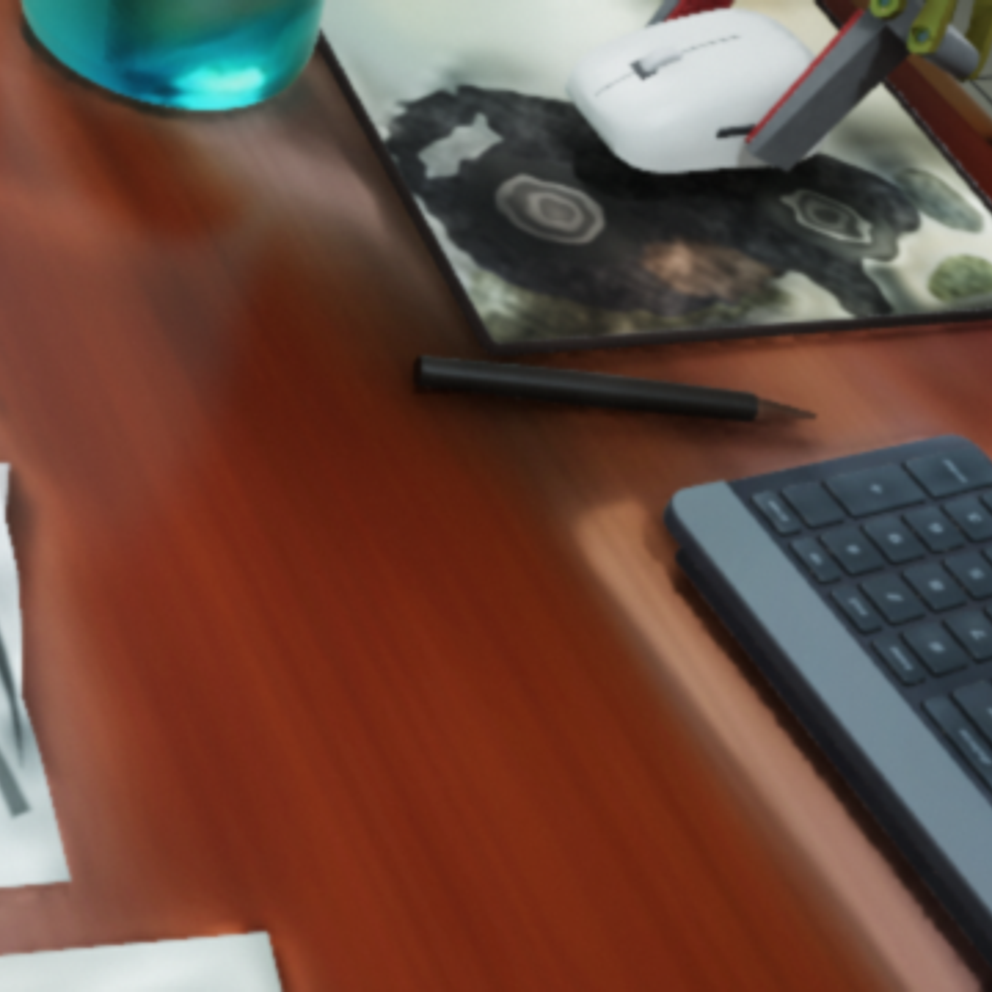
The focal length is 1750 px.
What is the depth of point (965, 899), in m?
0.423
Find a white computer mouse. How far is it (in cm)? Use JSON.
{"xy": [684, 81], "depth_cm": 58.9}
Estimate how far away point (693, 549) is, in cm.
48.2
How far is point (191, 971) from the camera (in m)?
0.382
